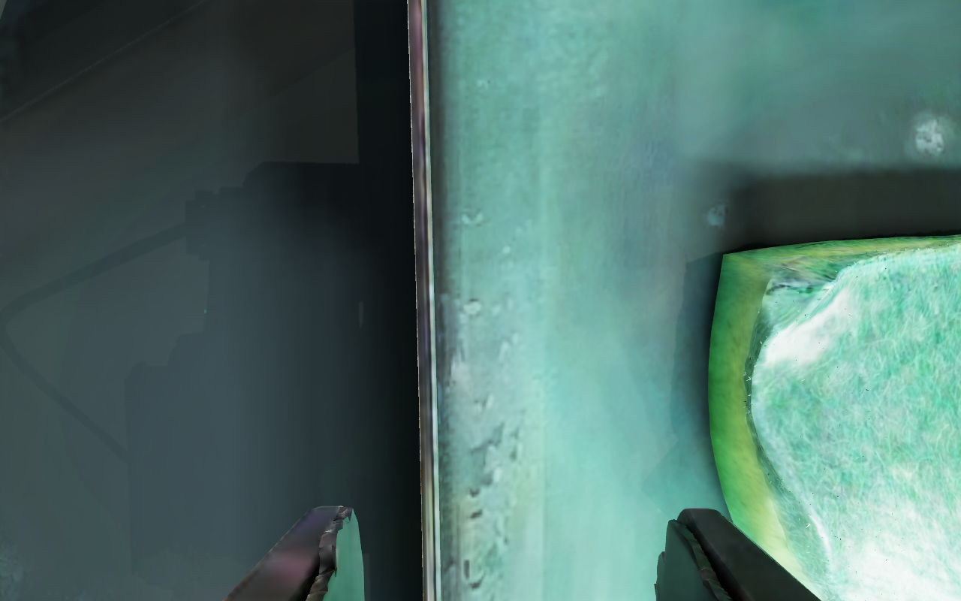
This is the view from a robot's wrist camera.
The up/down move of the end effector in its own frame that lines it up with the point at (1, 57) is 1.9 centimeters up.
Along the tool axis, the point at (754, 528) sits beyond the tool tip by 6.3 centimeters.
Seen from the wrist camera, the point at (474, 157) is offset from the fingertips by 0.4 centimeters left.
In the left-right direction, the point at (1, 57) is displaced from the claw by 7.6 centimeters left.
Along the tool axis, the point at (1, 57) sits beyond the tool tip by 9.0 centimeters.
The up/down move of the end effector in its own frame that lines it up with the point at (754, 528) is 5.1 centimeters down.
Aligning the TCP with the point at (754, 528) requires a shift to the right.
